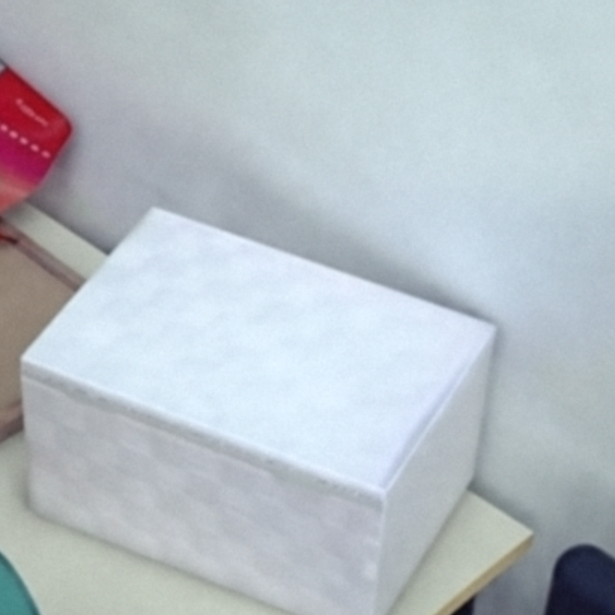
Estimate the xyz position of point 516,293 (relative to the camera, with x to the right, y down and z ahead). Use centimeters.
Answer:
(18.1, -1.2, 230.1)

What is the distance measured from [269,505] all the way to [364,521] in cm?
9.0

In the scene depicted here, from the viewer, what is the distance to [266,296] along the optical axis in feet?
7.710

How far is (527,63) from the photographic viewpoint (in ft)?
7.074

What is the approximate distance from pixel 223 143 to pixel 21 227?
304 millimetres

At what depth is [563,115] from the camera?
215.5 centimetres

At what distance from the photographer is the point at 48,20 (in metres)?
2.600

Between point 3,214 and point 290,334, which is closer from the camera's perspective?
point 290,334

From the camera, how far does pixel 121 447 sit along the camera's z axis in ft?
7.506

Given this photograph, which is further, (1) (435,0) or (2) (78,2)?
(2) (78,2)

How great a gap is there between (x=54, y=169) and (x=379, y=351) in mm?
552

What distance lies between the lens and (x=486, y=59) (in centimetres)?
218.8

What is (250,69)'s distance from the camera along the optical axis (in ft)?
7.922

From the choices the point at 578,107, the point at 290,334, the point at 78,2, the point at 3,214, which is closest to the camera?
the point at 578,107

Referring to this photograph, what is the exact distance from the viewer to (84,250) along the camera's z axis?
2.681m

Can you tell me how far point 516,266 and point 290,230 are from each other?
28.3 centimetres

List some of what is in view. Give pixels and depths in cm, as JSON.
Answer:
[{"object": "large white lidded box", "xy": [352, 391], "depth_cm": 226.2}]

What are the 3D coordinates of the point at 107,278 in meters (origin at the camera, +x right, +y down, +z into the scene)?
(-0.177, -0.025, 2.359)
